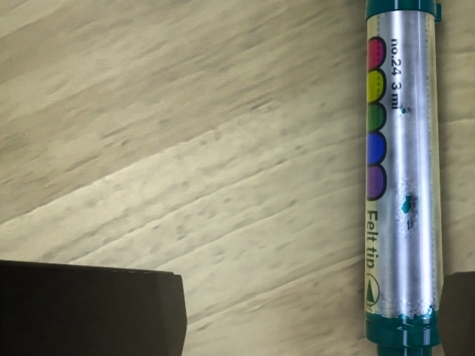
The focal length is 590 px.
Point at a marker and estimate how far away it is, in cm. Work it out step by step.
Location: (399, 37)
Opposite edges: (366, 186), (439, 186)
Span in pixels = 439 − 366 = 73 px
True span ≈ 1.8 cm
Distance = focal length × true span ÷ span in pixels = 590 × 1.8 ÷ 73 = 14.5 cm
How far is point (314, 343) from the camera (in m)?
0.161
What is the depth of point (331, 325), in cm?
16.0
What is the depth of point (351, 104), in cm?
16.3
